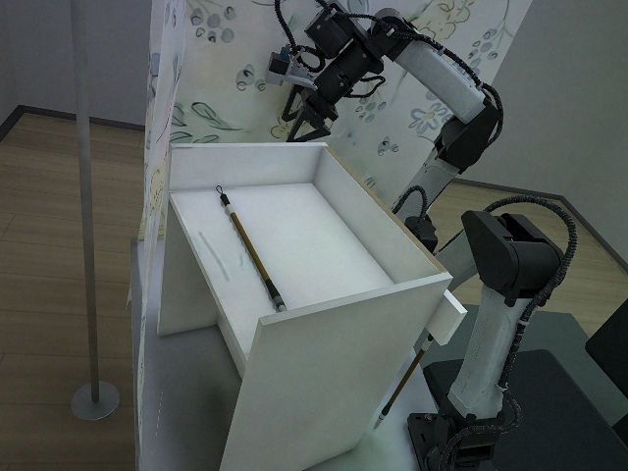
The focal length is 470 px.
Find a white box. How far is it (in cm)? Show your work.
Location: (297, 213)
Edge pixels: (312, 142), (312, 466)
Span in the image = 466 − 142 = 324 px
True span ≈ 49.3 cm
Depth = focal length × true span ÷ span in the image = 470 × 49.3 ÷ 324 = 71.5 cm
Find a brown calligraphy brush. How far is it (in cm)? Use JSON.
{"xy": [228, 206], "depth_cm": 64.7}
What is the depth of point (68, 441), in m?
1.362
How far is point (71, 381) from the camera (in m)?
1.504
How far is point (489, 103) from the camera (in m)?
0.815
